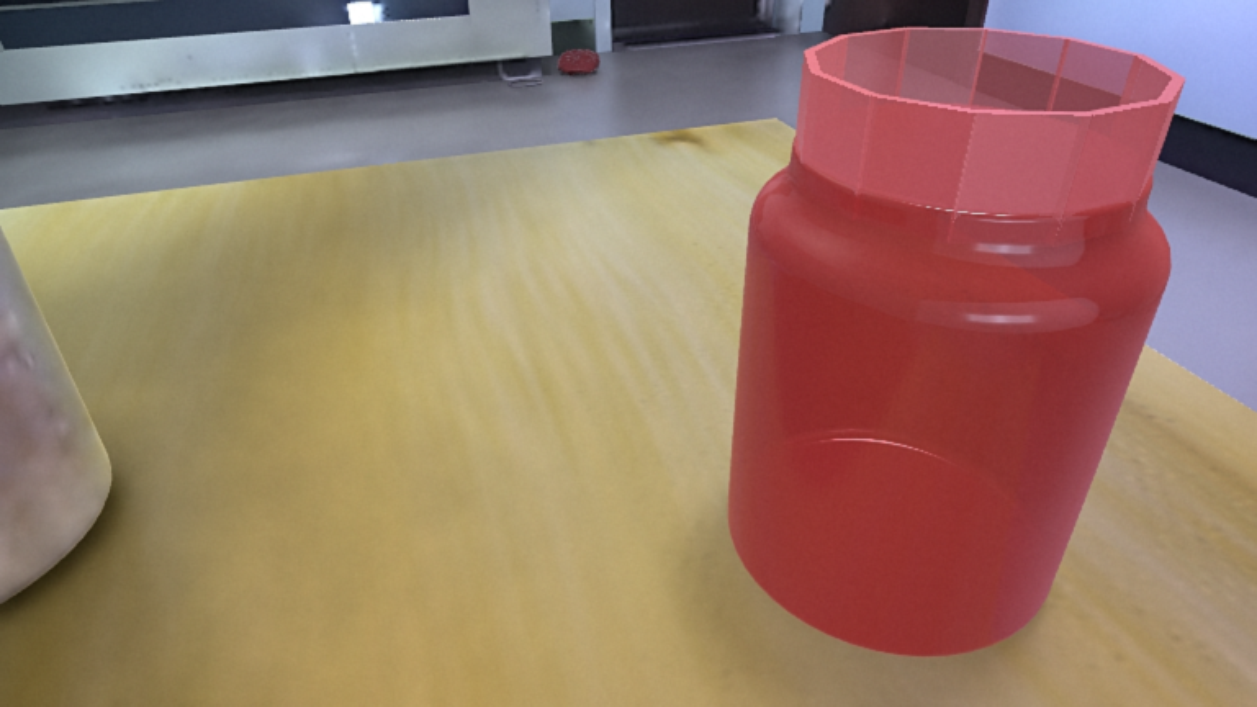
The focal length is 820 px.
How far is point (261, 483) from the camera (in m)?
0.17
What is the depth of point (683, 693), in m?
0.13
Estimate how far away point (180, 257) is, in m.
0.26
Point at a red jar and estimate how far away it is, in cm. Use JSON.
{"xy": [1031, 282], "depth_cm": 9.7}
